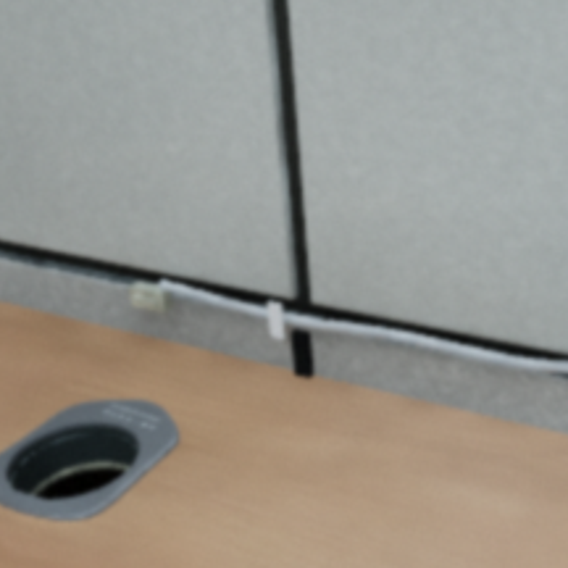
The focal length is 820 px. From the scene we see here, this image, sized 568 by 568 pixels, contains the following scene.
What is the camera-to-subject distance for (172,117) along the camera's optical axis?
1.326ft

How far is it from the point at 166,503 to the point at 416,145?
0.179 metres

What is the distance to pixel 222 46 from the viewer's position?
37.3 centimetres

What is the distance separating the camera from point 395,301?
0.378m

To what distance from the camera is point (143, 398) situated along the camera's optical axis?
0.416 metres

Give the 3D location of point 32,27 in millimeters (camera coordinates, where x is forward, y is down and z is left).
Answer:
(427, -121, 117)

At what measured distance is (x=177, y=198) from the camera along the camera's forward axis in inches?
16.67

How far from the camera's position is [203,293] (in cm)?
43.0

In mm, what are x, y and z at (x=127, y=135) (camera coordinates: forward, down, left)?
(424, -71, 74)

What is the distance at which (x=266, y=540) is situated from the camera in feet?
1.030

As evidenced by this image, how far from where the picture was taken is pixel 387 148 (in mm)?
349

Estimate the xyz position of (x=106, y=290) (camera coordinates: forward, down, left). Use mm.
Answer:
(477, 5, 96)

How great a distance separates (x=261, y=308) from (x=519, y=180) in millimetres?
149

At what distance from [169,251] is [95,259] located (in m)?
0.055

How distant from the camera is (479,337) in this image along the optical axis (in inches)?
14.47
